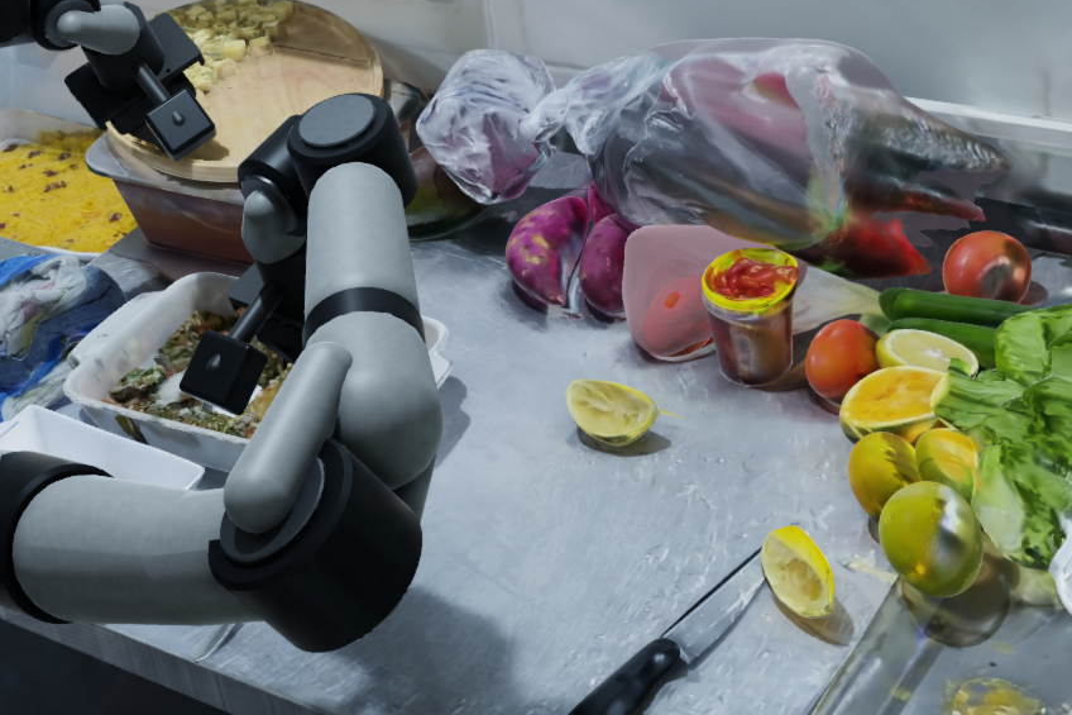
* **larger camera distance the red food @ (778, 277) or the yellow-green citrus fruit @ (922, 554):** The red food.
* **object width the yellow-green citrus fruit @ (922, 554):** 0.08 metres.
